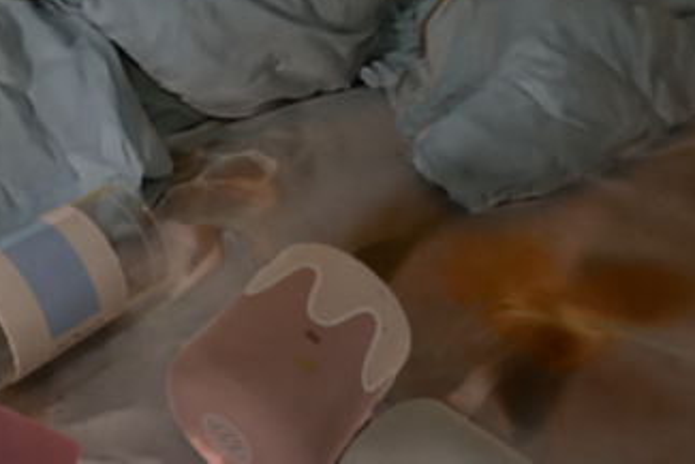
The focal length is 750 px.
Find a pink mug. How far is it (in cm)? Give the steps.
Location: (313, 317)
Edge pixels: (204, 457), (384, 282)
Size in pixels = sqrt((384 - 204)**2 + (457 - 282)**2) = 251 px
Actual size ~ 11.5 cm
Depth = focal length * actual size / size in pixels = 750 * 11.5 / 251 = 34.4 cm
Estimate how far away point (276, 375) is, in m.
0.303
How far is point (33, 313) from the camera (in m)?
0.397
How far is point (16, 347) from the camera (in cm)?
39.1
